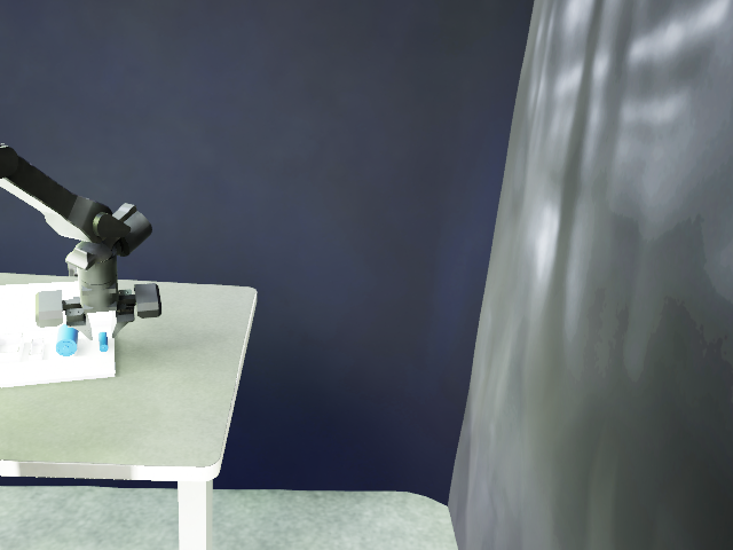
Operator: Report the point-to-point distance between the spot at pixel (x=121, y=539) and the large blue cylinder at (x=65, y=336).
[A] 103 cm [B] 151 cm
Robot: [A]
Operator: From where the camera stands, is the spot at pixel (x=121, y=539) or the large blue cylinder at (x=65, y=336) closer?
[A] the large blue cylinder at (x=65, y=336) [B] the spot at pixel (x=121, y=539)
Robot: [A]
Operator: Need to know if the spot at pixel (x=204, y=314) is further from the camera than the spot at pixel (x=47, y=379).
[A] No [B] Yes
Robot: [B]
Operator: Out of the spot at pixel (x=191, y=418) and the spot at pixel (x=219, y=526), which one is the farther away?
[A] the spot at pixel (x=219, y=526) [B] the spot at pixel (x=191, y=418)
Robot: [A]
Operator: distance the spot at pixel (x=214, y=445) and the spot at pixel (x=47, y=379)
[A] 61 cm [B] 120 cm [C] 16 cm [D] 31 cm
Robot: [D]
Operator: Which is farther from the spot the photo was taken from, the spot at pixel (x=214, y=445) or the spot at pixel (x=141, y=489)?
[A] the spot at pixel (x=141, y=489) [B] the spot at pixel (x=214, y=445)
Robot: [A]
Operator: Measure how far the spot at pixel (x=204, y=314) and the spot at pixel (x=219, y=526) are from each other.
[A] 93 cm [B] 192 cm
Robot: [A]
